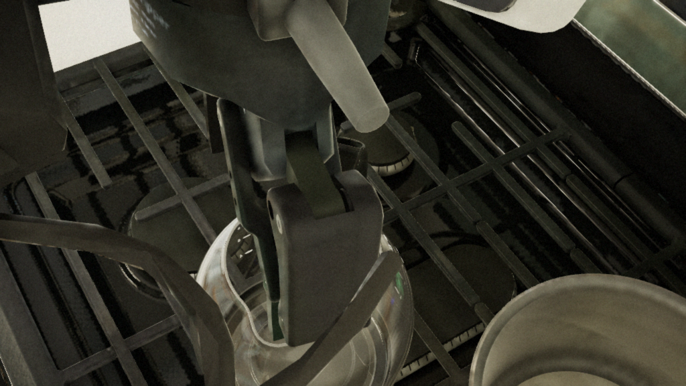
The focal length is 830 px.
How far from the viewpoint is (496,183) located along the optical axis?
0.810 meters

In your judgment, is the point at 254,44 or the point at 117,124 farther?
the point at 117,124

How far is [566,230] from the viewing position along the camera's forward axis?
0.778 m

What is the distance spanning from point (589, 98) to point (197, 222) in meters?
0.393

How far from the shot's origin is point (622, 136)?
77.9cm

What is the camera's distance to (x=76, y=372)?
23.56 inches

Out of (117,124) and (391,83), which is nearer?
(117,124)

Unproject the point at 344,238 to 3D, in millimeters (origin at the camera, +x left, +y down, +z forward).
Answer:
(0, 12, 221)

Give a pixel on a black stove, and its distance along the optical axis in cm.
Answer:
(631, 194), 72.8 cm

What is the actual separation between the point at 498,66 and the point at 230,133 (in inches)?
24.05

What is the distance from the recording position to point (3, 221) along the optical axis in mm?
144

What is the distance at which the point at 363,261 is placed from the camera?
232 mm

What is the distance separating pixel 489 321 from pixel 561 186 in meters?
0.206

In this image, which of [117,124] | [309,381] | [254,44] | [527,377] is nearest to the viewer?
[309,381]

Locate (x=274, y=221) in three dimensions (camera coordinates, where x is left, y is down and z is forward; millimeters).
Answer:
(19, 8, 228)

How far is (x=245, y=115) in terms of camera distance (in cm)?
24.4

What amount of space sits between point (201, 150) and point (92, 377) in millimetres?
262

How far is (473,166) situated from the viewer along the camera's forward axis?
0.822m
